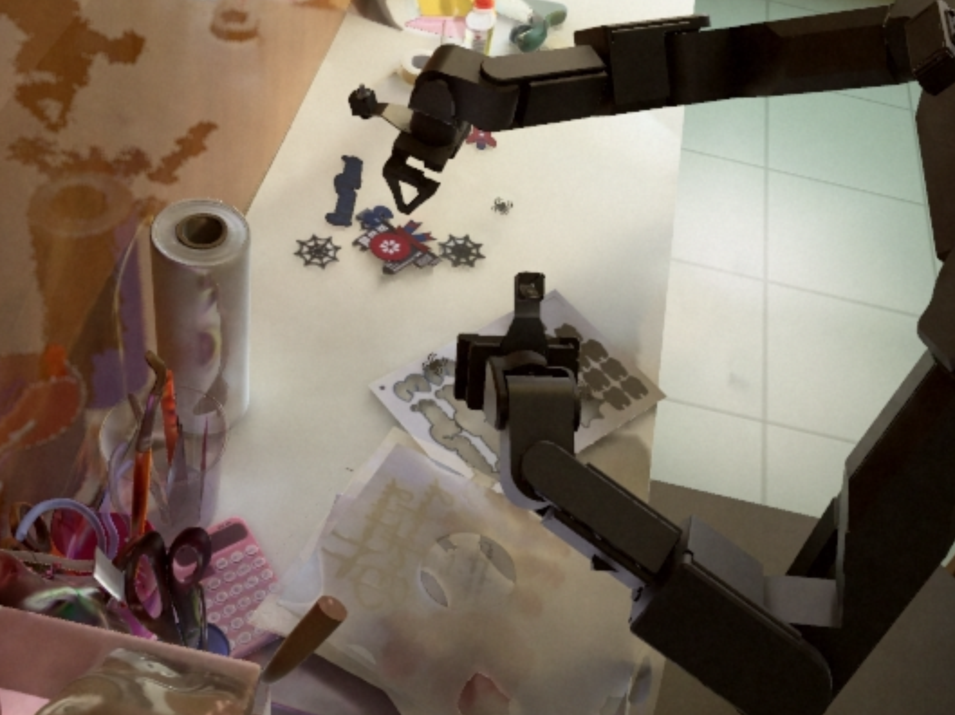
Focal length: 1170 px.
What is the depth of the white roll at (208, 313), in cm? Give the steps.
Actual size: about 9.1 cm
Endpoints: (155, 313), (248, 313)
Apparent size = 248 - 155 = 93 px
Depth = focal length * actual size / apparent size = 1170 * 9.1 / 93 = 114.5 cm
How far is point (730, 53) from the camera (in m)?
1.409
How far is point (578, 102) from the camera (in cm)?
136.2
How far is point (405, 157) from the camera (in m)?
1.369
